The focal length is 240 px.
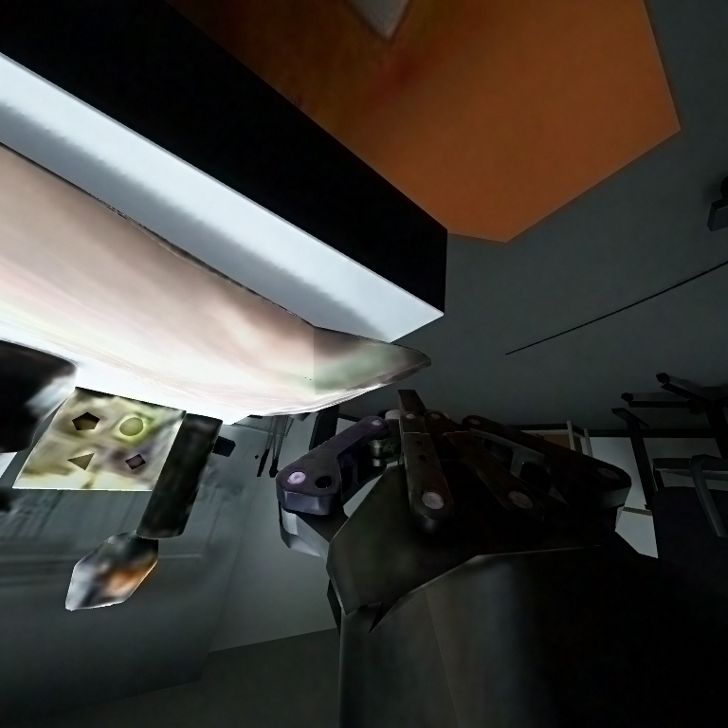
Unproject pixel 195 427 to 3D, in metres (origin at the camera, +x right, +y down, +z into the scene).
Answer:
(-0.348, 0.132, 0.497)

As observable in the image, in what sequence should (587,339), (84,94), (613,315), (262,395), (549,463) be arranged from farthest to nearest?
(587,339) → (613,315) → (262,395) → (549,463) → (84,94)

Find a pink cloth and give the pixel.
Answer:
[158,302]

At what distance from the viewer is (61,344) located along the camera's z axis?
11.8cm

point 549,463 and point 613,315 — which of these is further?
point 613,315

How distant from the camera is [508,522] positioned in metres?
0.07

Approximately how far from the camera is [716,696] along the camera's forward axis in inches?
0.91

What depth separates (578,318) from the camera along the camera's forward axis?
1009mm

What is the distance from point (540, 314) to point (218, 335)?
1260 millimetres

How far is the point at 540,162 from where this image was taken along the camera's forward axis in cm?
54.1

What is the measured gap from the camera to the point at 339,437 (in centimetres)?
10.5

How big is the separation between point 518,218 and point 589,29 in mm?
317

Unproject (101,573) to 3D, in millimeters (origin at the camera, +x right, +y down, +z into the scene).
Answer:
(-431, 344, 395)

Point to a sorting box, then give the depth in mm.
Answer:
(102, 459), 369 mm

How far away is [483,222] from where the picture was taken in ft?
2.25

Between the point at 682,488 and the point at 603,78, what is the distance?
1.81m

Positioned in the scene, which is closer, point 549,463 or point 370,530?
point 370,530

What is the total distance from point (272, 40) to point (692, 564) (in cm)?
233.1

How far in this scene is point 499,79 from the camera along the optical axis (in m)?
0.44
